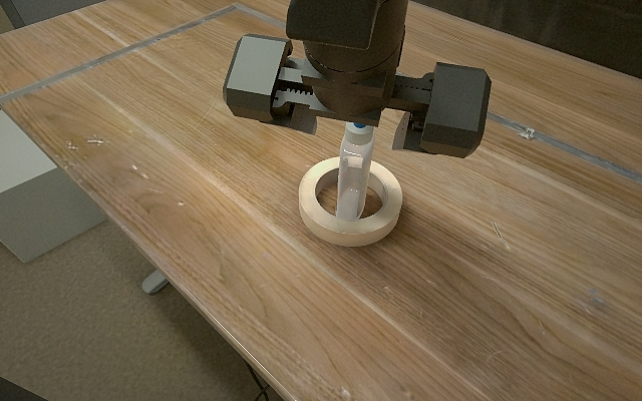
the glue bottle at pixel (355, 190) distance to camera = 391 millimeters.
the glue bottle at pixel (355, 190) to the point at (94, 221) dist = 1421 millimeters.
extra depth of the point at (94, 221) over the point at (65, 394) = 373 millimeters.
